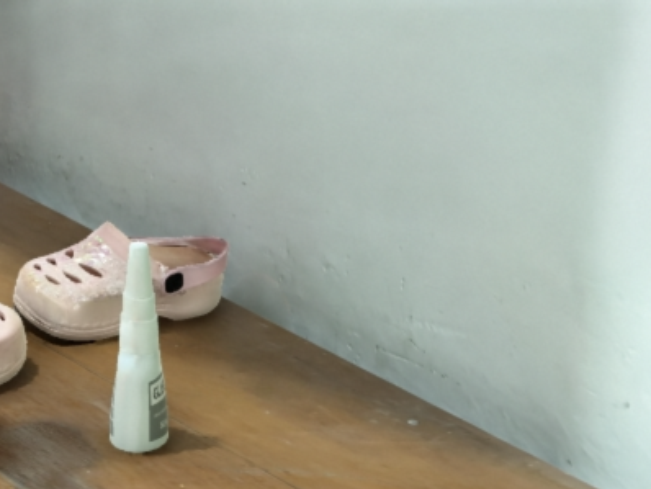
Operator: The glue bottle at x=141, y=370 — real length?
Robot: 0.10 m
